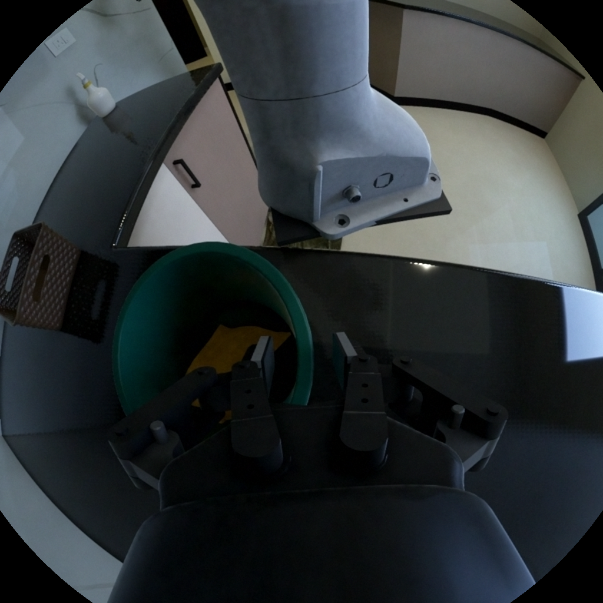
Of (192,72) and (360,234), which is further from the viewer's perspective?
(360,234)

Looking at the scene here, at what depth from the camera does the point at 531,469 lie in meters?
0.169

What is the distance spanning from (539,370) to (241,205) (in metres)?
0.962

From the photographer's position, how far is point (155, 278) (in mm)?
179

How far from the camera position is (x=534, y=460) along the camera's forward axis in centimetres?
17.1

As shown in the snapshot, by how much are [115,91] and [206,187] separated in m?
0.745

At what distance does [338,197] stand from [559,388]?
14.34 inches

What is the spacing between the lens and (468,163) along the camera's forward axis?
1227 millimetres

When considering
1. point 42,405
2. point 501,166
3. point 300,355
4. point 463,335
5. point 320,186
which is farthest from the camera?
point 501,166

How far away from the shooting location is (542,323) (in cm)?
21.2

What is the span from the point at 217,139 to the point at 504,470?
37.51 inches

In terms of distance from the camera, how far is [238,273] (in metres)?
0.196

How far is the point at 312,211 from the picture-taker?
232mm

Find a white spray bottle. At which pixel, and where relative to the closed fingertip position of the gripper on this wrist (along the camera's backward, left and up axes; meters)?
(100, 101), offset (-0.302, 0.663, 0.691)

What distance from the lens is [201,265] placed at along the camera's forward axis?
0.190 metres

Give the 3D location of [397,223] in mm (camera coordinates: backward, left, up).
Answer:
(-1185, -488, 398)

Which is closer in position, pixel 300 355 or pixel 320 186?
pixel 300 355

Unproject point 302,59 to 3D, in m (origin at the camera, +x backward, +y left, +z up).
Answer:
(-0.100, -0.001, 0.142)

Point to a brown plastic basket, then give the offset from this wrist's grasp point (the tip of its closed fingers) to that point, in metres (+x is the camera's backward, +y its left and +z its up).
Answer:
(40,274), offset (-0.208, 0.606, 0.093)
